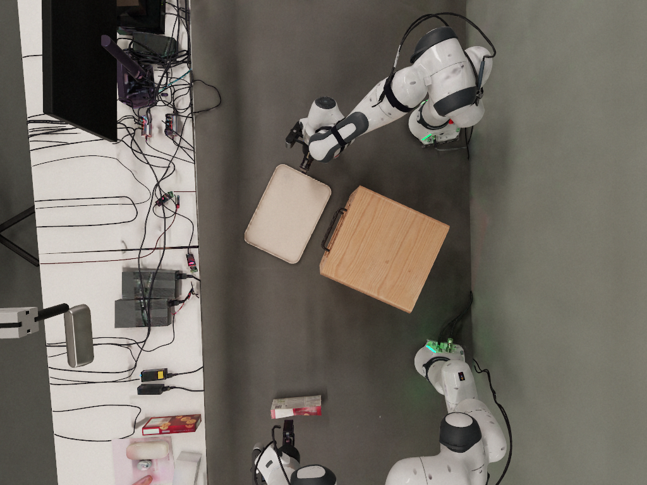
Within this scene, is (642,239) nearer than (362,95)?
Yes

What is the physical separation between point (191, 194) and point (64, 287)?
0.699 metres

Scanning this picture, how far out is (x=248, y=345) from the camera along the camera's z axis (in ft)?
5.179

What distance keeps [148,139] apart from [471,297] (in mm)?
1581

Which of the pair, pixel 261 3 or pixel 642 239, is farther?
pixel 261 3

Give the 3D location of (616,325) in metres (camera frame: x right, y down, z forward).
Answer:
(0.681, 0.193, 0.826)

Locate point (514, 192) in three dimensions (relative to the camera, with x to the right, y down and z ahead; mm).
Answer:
(661, -171, 1229)

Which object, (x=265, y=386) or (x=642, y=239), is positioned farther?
(x=265, y=386)

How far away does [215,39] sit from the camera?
153.6 cm

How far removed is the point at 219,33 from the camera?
1.535m

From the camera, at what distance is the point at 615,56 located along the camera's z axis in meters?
0.808

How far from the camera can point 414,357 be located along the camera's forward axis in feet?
5.245

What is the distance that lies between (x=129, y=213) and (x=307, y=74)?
0.989m

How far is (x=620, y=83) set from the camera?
0.797m

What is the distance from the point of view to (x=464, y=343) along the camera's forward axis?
1.602m

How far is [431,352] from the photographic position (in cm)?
151.4

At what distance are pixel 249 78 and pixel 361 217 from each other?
83.1cm
